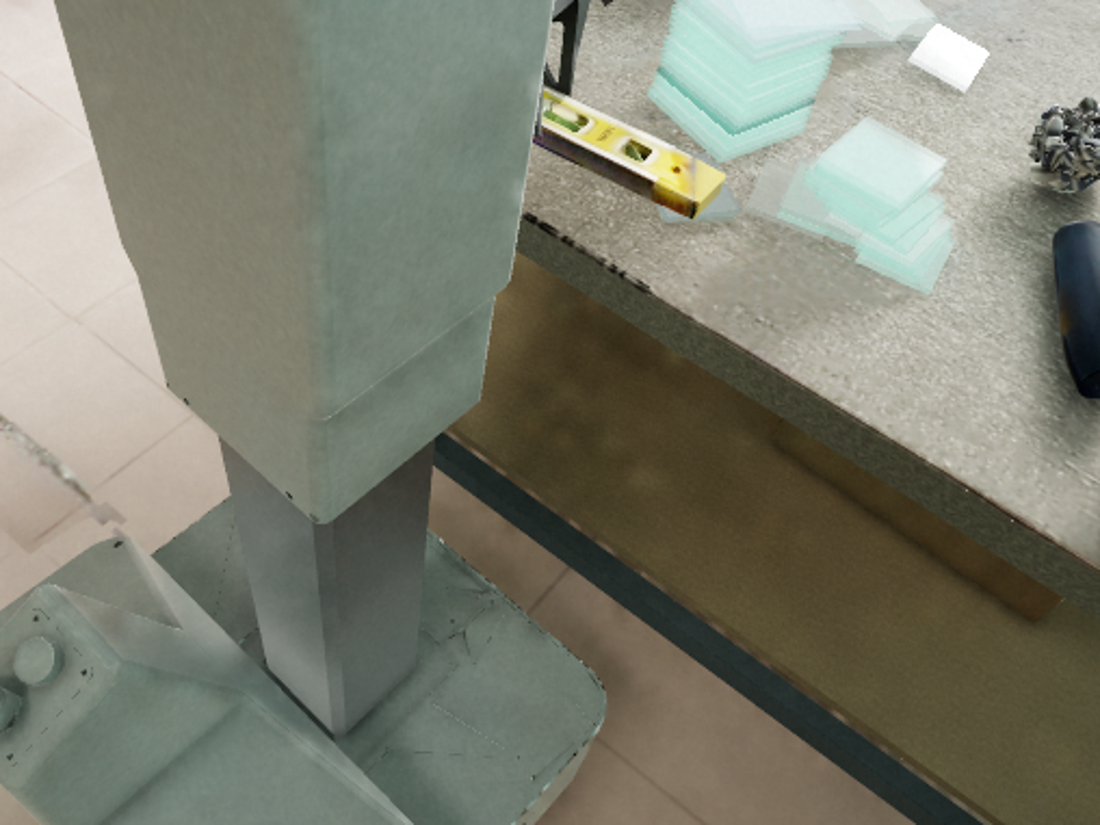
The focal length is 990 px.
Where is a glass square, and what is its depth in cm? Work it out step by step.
Pixel: (895, 180)
Endpoints: (842, 138), (924, 185)
Apparent size = √((924 - 842)² + (185 - 138)²) = 95 px
Physical size ≈ 6.7 cm
Depth = focal length · physical size / apparent size = 990 · 6.7 / 95 = 69.8 cm
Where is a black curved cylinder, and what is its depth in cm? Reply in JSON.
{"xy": [1083, 280], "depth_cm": 69.5}
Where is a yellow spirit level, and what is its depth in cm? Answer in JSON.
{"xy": [590, 131], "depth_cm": 70.2}
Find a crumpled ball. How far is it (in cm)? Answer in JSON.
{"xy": [1072, 135], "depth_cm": 77.5}
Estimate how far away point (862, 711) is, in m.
1.11
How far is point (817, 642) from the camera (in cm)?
115.6
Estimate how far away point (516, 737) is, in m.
1.05
